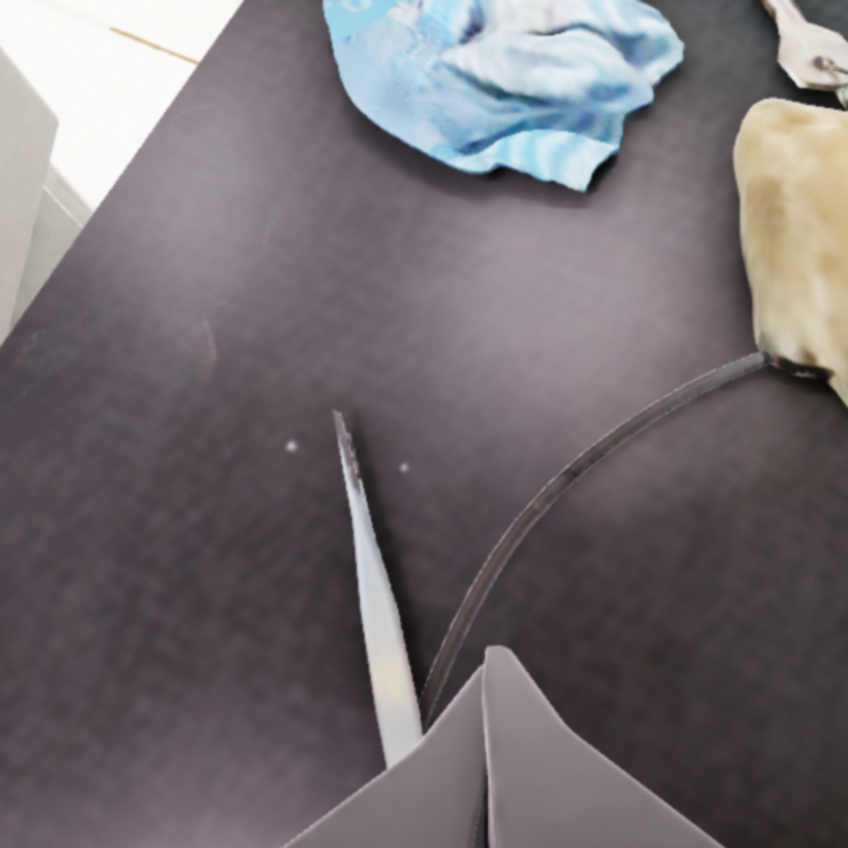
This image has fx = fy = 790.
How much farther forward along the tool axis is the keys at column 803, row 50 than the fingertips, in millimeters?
Approx. 144 mm

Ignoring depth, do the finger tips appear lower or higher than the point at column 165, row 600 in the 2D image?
Lower

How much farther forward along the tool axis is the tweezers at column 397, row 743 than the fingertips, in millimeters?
Approx. 42 mm

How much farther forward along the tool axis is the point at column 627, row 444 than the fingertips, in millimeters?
Approx. 84 mm

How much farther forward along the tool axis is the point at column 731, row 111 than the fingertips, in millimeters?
Approx. 139 mm

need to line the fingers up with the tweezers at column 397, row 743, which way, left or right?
Left

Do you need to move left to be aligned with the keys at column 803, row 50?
No

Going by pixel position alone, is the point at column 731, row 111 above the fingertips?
Yes

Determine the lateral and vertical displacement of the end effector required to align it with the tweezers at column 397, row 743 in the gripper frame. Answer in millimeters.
21 mm to the left / 43 mm down

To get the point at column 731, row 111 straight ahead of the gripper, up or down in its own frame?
Up

